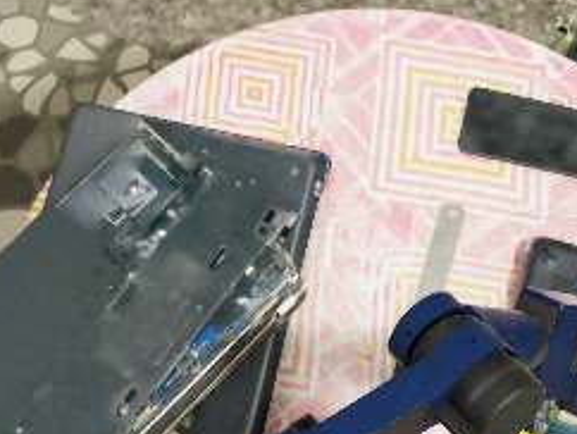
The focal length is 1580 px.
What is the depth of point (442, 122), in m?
1.621
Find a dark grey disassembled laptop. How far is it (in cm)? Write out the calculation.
Pixel: (53, 401)
Edge pixels: (26, 226), (202, 402)
Apparent size = sqrt((202 - 26)^2 + (402 - 226)^2) = 249 px
True size ≈ 23.6 cm
Distance = focal length * true size / apparent size = 1580 * 23.6 / 249 = 149.8 cm
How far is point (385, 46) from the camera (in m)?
1.648
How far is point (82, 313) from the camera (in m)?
1.469
